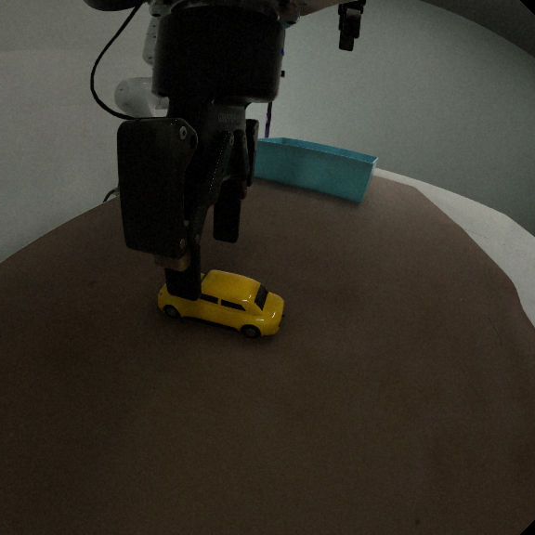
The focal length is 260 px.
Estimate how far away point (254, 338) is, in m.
0.199
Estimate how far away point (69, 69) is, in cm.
61.3
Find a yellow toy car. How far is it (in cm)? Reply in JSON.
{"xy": [231, 313], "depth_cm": 19.6}
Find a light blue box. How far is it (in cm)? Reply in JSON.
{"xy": [340, 178], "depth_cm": 54.1}
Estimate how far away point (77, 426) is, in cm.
11.4
